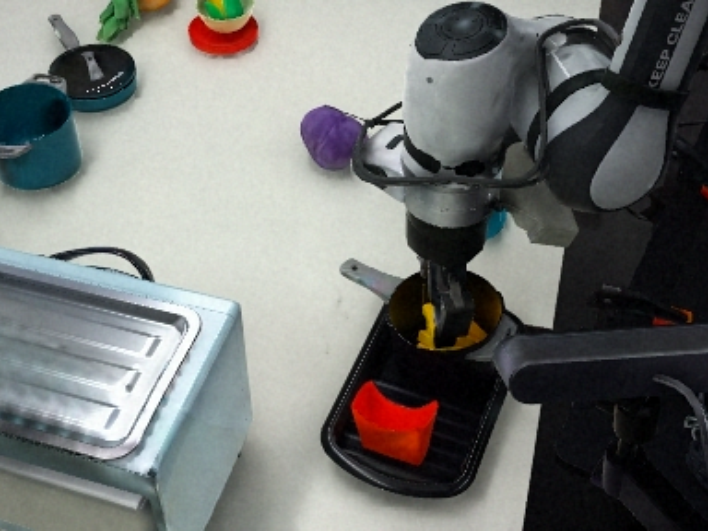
### Tell me the distance from the viewpoint to the red plate at pixel (209, 41).
Approximately 1.507 meters.

### Tell me the distance from the viewpoint to the light blue toaster oven at pixel (216, 408).
Approximately 0.935 meters.

### Tell me the distance from the viewpoint to the surface at (472, 364).
Approximately 1.058 meters.

### Tell me the distance from the viewpoint to the teal pot at pixel (13, 139).
Approximately 1.369 meters.

